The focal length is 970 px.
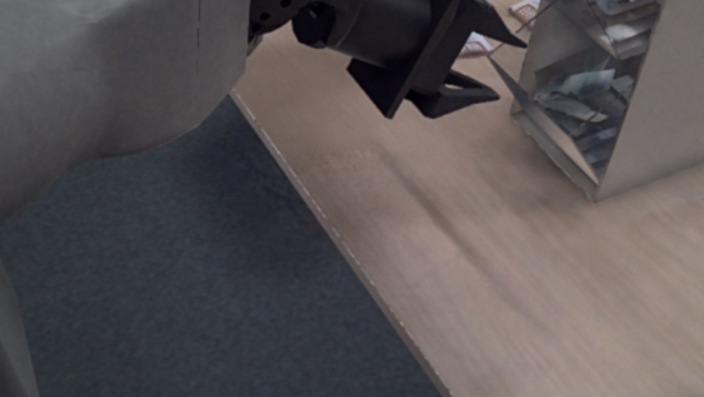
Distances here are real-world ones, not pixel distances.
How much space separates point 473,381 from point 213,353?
1048 mm

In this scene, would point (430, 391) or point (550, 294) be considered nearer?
point (550, 294)

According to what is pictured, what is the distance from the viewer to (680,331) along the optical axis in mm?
657

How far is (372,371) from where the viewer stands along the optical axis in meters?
1.573

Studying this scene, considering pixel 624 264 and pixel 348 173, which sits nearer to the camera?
pixel 624 264

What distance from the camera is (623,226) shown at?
74.0 cm

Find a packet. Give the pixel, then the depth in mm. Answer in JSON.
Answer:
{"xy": [558, 104], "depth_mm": 763}

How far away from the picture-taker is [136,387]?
1.596 meters

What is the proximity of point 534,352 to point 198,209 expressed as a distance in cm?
133.2

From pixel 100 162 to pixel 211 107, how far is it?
1623 mm

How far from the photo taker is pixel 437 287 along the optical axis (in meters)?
0.710

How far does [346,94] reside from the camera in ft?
2.974

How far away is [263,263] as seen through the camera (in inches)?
70.27

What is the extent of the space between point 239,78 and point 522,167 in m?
0.343

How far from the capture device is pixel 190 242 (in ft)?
6.059

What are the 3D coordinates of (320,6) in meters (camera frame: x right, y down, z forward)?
(-0.019, -0.119, 0.602)

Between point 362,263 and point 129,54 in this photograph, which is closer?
point 129,54

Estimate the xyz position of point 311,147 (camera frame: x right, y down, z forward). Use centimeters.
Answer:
(-3.5, -4.5, 85.1)
